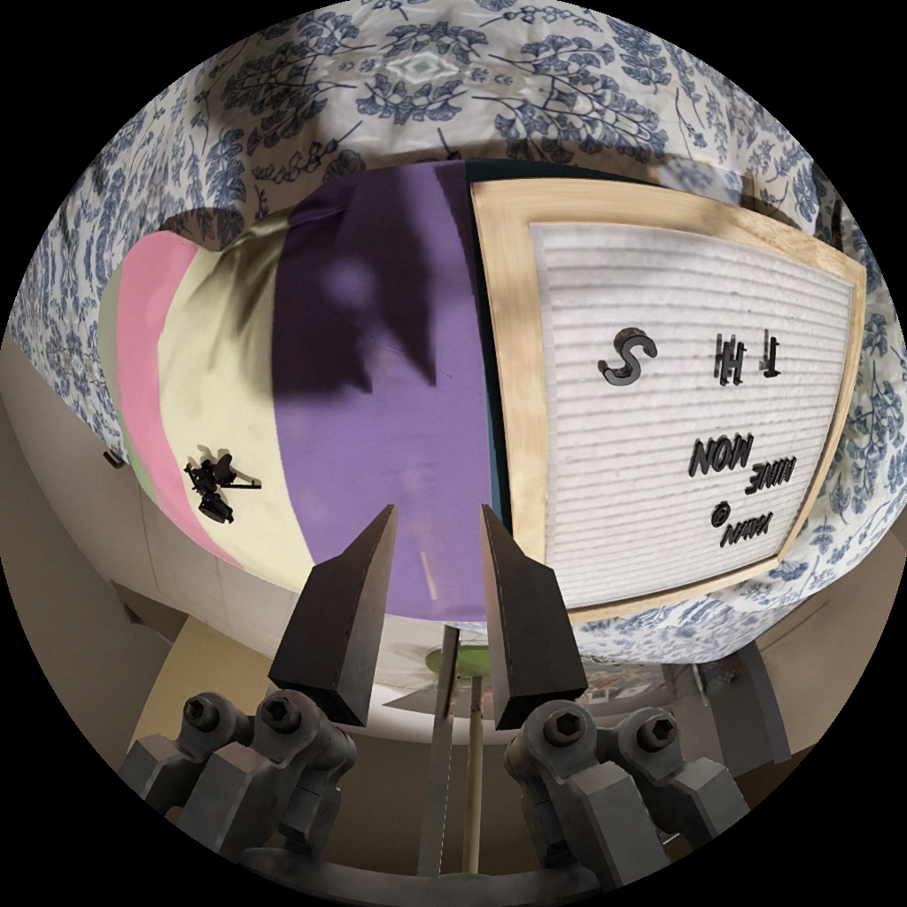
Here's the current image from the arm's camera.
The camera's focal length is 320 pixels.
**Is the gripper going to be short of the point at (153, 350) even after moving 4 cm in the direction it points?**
Yep.

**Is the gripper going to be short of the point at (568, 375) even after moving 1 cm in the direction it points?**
Yep.

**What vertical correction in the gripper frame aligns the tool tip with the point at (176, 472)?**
Down 2.4 cm.

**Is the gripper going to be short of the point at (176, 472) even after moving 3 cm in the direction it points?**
Yep.

